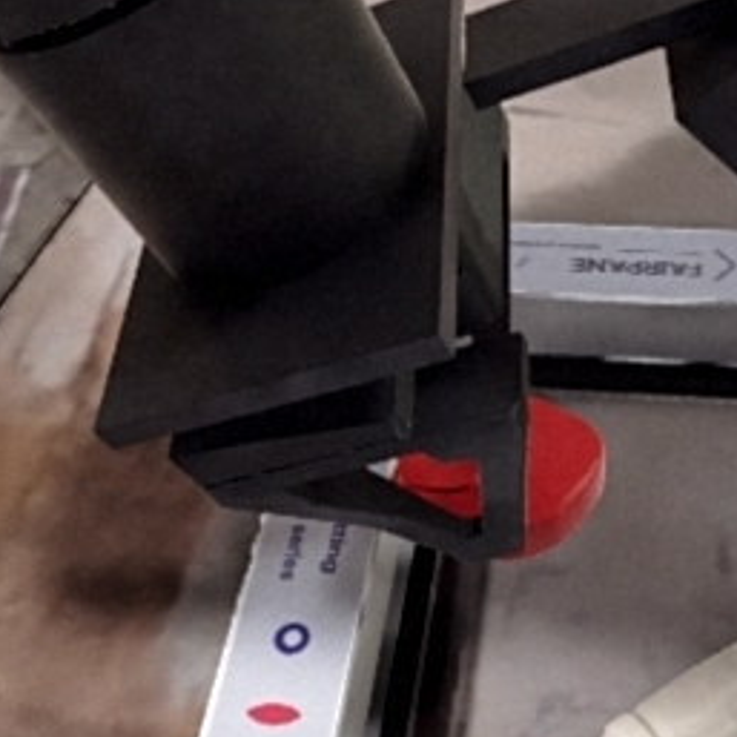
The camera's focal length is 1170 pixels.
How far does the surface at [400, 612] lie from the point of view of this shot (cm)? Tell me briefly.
About 32.7cm.
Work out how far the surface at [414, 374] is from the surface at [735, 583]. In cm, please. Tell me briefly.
It's about 15.3cm.
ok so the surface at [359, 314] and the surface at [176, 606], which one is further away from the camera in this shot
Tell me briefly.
The surface at [176, 606] is further.
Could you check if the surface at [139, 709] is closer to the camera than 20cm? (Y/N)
N
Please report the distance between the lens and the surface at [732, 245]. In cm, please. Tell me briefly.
Roughly 36.6cm.
